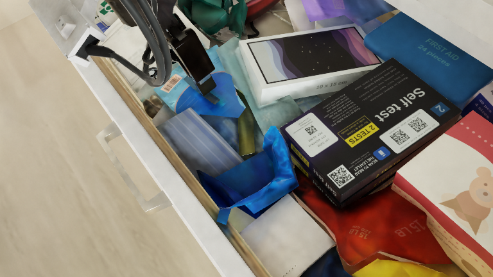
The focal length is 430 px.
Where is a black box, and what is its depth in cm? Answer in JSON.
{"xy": [361, 138], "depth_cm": 47.4}
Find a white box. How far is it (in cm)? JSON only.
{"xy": [286, 63], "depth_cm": 54.5}
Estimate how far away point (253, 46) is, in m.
0.562
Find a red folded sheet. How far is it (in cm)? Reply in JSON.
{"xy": [357, 221], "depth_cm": 43.6}
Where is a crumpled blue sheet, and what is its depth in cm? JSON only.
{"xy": [274, 164], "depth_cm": 48.2}
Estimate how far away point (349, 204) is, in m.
0.466
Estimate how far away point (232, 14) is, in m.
0.652
